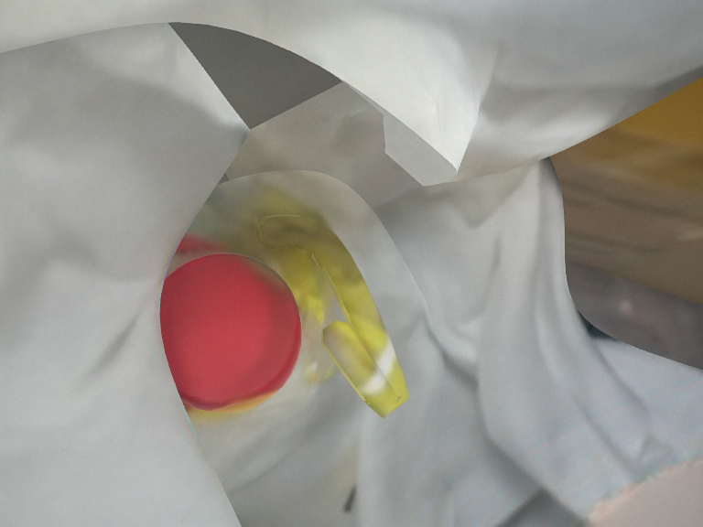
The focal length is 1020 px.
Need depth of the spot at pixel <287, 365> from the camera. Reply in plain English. About 258 mm from the camera.
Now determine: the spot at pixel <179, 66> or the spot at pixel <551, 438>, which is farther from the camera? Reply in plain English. Probably the spot at pixel <551, 438>.
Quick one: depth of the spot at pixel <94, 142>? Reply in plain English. Depth: 190 mm.
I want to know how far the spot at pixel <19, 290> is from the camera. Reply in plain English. 212 mm from the camera.
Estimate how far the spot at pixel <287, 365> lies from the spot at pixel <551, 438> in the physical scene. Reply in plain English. Somewhere around 157 mm.
